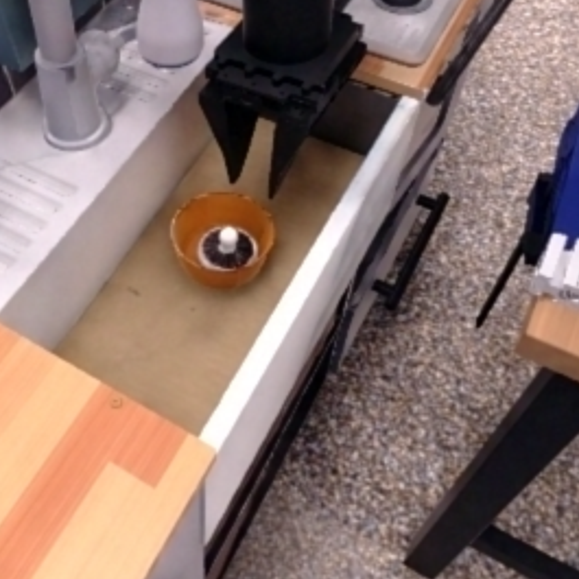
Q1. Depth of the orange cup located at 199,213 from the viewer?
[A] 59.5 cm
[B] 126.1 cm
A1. A

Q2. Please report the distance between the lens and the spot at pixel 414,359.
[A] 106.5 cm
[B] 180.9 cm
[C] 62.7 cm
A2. A

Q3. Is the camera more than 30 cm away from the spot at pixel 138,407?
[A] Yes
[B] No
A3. A

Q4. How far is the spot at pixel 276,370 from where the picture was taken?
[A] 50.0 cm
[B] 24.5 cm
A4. A

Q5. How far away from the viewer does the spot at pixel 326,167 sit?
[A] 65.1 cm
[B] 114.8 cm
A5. A

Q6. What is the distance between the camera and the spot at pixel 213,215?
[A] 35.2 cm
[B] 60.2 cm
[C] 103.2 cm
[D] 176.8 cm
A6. B

